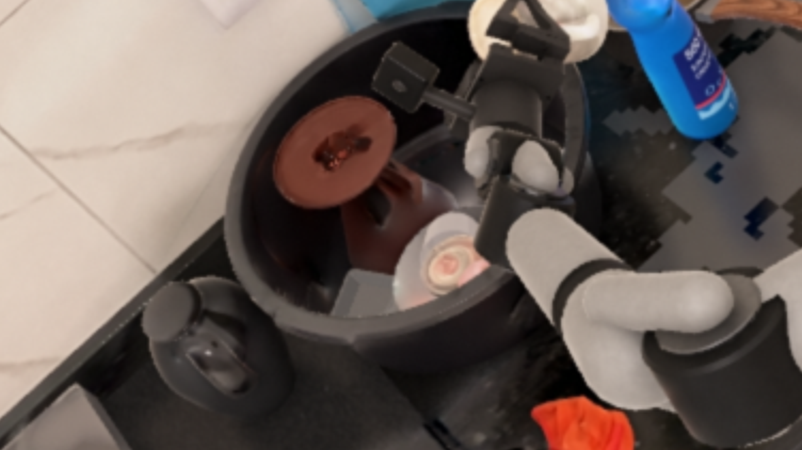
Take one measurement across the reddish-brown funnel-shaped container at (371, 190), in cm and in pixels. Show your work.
Physical size: about 16.5 cm
Edges: (302, 119), (415, 235)
Size in the image = sqrt((415 - 302)^2 + (235 - 119)^2) = 162 px
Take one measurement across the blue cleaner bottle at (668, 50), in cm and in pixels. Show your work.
Physical size: about 6.0 cm
Edges: (642, 66), (699, 32)
Size in the image = sqrt((699 - 642)^2 + (66 - 32)^2) = 66 px
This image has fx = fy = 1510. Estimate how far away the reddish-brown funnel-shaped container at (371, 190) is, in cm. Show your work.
Depth = focal length * physical size / size in the image = 1510 * 16.5 / 162 = 153.8 cm
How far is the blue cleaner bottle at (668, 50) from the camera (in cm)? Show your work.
Depth = focal length * physical size / size in the image = 1510 * 6.0 / 66 = 137.3 cm
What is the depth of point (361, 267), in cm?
158.2
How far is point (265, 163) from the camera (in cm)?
156.4
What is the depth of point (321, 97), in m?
1.593
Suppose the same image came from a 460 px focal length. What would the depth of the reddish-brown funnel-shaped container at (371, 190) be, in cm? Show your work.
Depth = focal length * physical size / size in the image = 460 * 16.5 / 162 = 46.9 cm
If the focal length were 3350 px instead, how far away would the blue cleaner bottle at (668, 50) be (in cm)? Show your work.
Depth = focal length * physical size / size in the image = 3350 * 6.0 / 66 = 304.5 cm
